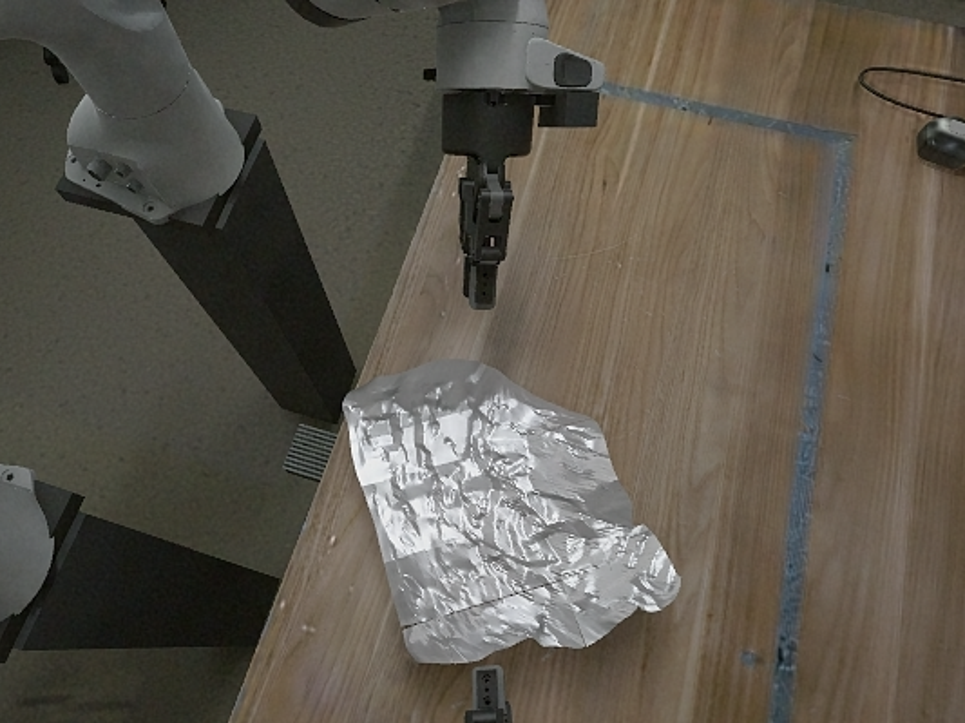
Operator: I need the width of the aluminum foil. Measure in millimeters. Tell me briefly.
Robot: Just about 223 mm.
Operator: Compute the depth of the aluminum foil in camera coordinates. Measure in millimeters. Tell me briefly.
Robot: Roughly 642 mm from the viewpoint.
